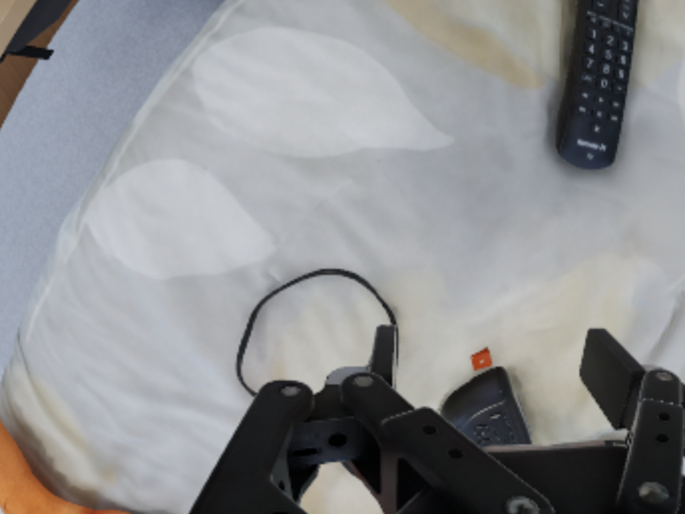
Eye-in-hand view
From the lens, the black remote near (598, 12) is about 23.5 centimetres away.
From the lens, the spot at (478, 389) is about 32.6 centimetres away.
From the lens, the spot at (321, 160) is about 31.0 centimetres away.
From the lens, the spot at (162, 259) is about 33.8 centimetres away.
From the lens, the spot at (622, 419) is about 11.4 centimetres away.
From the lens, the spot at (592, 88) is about 25.2 centimetres away.
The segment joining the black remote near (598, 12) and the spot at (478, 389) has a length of 28.9 centimetres.
